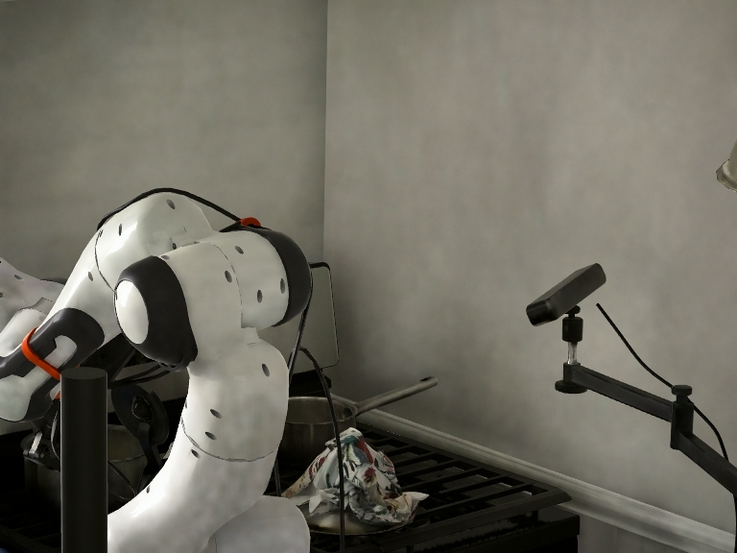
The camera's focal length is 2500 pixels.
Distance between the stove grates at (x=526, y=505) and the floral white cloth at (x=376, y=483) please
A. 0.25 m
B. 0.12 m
A.
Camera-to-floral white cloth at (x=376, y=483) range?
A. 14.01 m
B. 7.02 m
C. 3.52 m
C.
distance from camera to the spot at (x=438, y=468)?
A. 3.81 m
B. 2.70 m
A.
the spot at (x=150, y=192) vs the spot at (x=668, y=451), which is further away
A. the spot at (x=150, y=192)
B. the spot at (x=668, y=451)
B.
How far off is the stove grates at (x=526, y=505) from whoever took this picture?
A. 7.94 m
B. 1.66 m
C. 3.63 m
C.
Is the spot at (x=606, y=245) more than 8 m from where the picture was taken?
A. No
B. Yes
A.
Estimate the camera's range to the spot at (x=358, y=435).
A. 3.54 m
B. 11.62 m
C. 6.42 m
A.
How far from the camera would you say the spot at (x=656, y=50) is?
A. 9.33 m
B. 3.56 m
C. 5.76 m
B.
